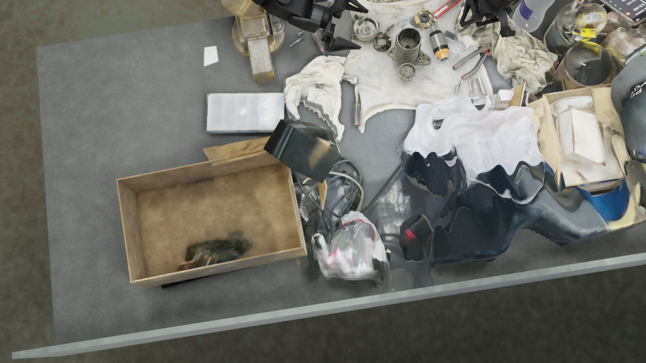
The z-distance from the camera to the dark brush holder @ (375, 42) is 196 cm.
In this image, the depth of the cardboard box @ (182, 212) is roughly 185 cm.
The direct distance between the dark brush holder @ (375, 42) and pixel (486, 8) works out to 35 cm.
